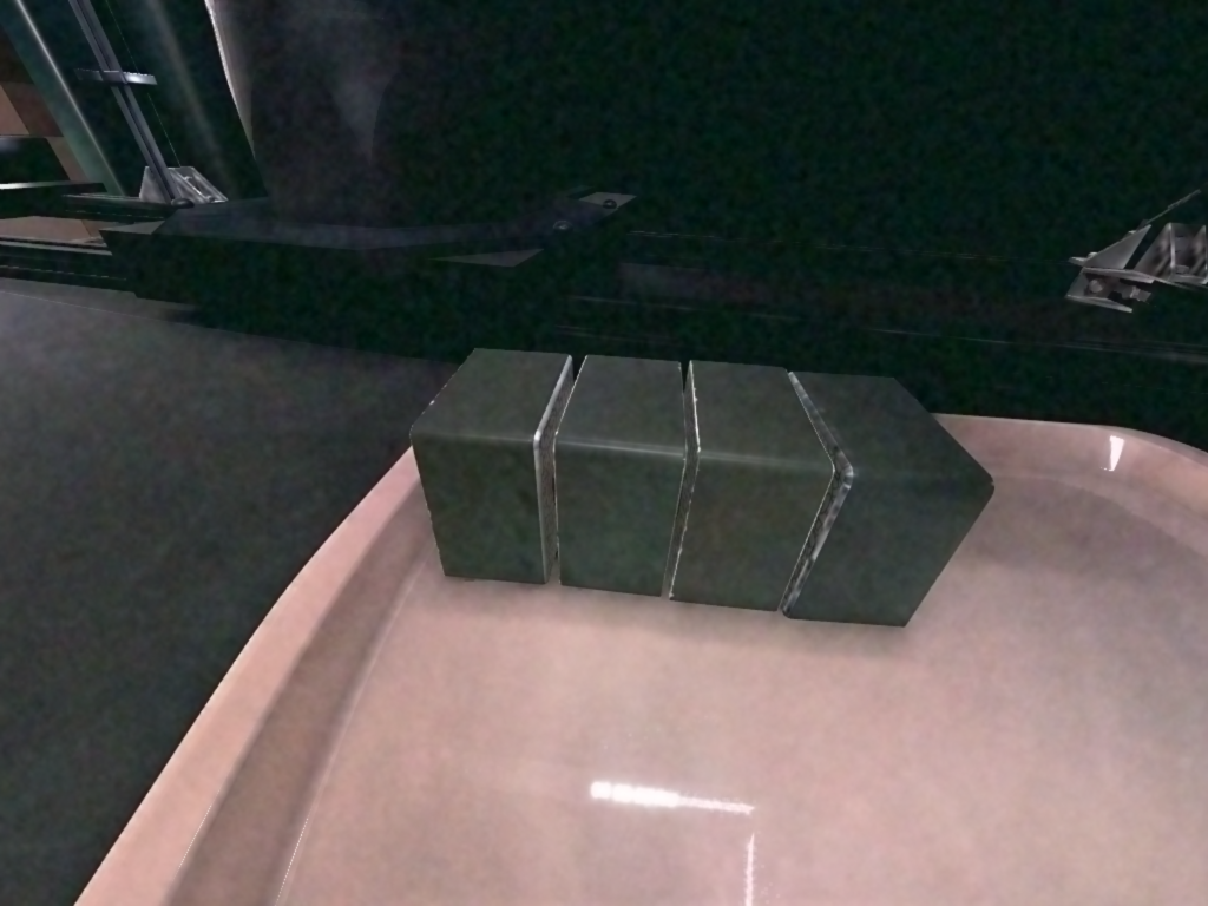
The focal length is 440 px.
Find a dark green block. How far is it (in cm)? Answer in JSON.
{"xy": [622, 499], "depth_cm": 7.4}
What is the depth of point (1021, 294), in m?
0.303
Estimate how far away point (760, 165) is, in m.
0.309
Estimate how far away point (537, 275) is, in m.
0.173
